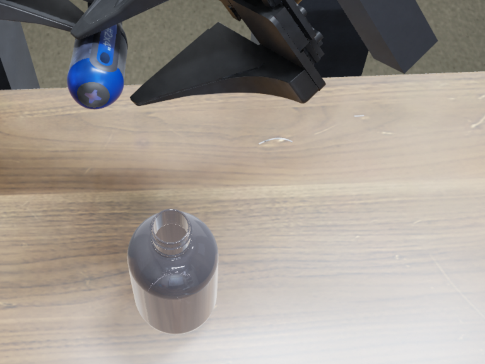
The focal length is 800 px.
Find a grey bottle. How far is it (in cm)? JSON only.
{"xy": [163, 277], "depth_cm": 52.3}
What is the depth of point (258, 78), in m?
0.470
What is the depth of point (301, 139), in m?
0.701
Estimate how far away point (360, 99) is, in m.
0.722
